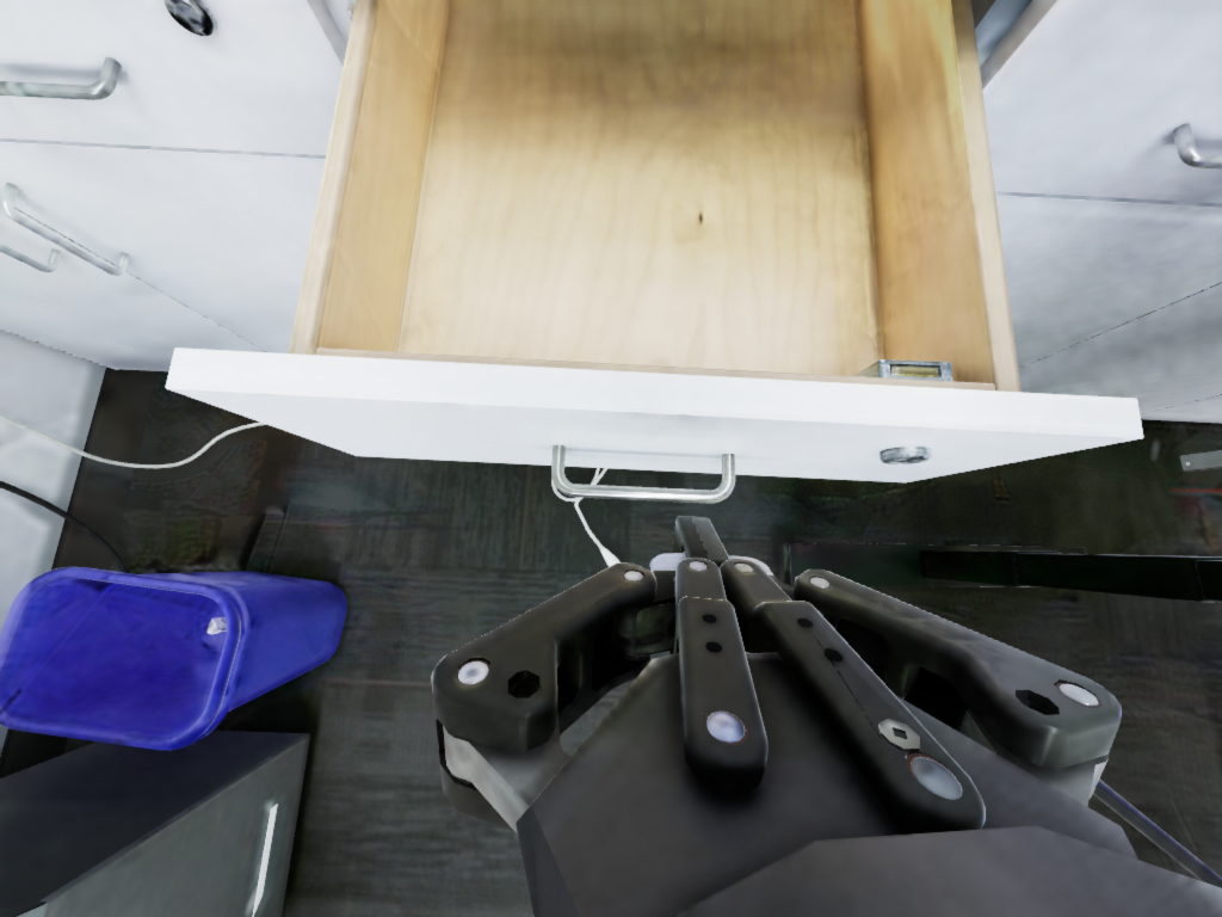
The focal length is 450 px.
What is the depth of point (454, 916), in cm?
83.1
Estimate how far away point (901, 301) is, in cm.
29.7
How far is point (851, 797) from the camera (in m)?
0.063
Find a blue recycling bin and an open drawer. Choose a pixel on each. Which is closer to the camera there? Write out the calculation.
Blue recycling bin: at (116, 651), depth ≈ 73.8 cm
Open drawer: at (591, 213), depth ≈ 32.9 cm
Comparison: 32.9 < 73.8
Closer to the camera: open drawer
